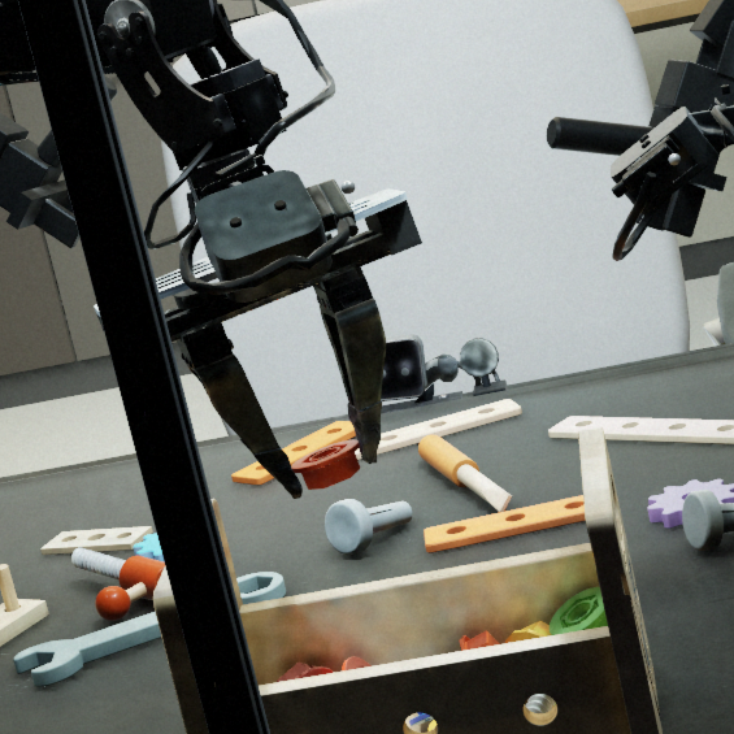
<question>How far is the red nut @ 333,468 from where the picture was taken?</question>
<answer>1.02 metres</answer>
<question>What's the distance to the point at 513,634 from the camera position?</question>
<answer>1.04 metres</answer>
<question>Tell me the distance from the viewpoint to the orange strip @ 552,509.</question>
<answer>1.30 metres</answer>
